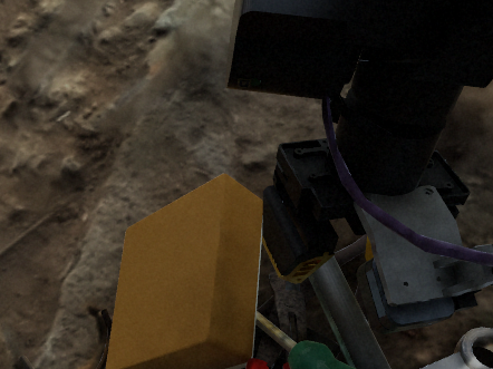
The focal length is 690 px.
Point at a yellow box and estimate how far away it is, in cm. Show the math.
Location: (160, 298)
Edge pixels: (119, 274), (258, 285)
Apparent size = √((258 - 119)² + (285 - 274)²) = 139 px
Real size ≈ 11.2 cm
Depth = focal length · real size / apparent size = 690 · 11.2 / 139 = 55.6 cm
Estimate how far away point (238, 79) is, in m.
0.355
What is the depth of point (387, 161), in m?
0.384
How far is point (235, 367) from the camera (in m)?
0.495
